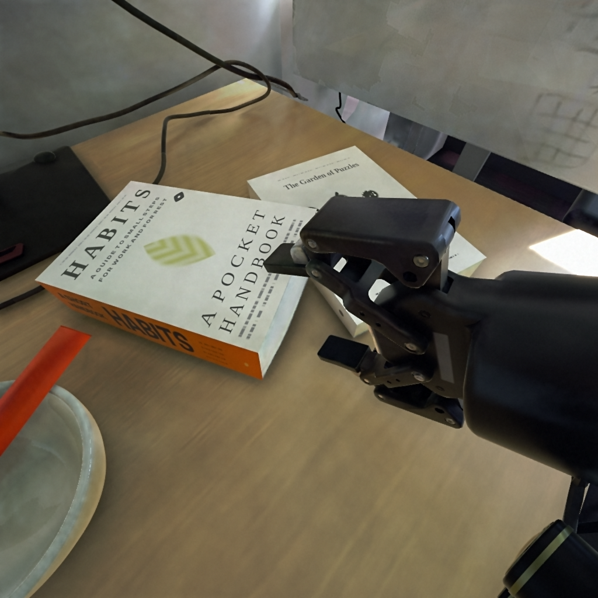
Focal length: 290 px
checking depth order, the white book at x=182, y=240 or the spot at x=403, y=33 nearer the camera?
white book at x=182, y=240
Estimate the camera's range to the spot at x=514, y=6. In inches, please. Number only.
14.9
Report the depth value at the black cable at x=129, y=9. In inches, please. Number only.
12.0
